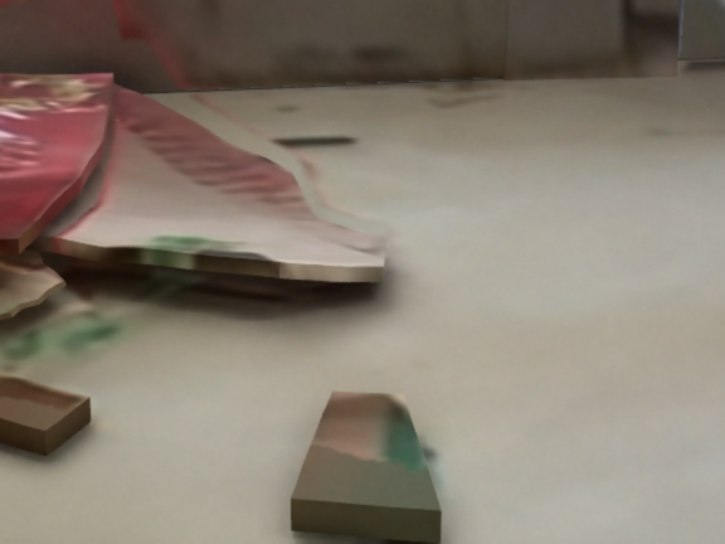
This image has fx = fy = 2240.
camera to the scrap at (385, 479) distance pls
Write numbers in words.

three hundred thirty-four millimetres

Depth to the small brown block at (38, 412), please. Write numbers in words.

three hundred fifty-four millimetres

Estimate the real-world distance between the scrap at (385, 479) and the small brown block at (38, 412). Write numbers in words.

fifty-nine millimetres

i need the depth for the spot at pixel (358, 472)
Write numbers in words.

three hundred thirty-five millimetres

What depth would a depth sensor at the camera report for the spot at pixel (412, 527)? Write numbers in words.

three hundred twenty-seven millimetres

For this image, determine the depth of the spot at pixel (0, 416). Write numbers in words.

three hundred fifty-two millimetres

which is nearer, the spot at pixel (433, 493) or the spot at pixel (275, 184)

the spot at pixel (433, 493)

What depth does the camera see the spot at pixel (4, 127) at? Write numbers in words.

four hundred fifty-one millimetres

